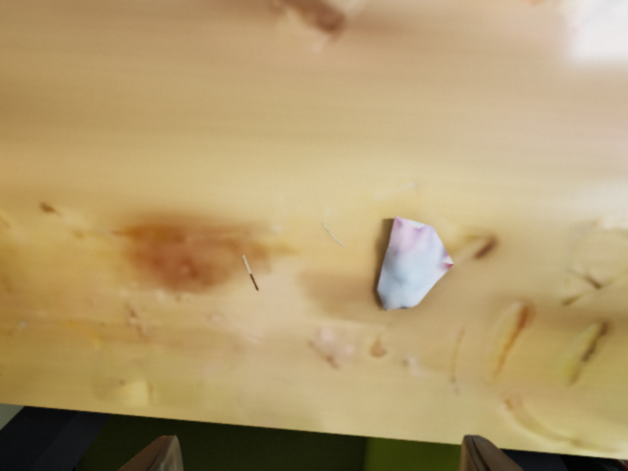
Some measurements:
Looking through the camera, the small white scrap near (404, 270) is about 0.234 meters away.
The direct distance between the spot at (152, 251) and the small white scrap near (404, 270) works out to 0.118 meters.
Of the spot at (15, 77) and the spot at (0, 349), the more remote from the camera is the spot at (0, 349).
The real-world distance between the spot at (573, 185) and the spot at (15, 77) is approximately 0.250 meters.
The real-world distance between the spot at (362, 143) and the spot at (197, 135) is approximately 0.073 meters.
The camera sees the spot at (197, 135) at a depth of 0.234 meters.
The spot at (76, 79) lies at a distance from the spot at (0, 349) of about 0.142 meters.
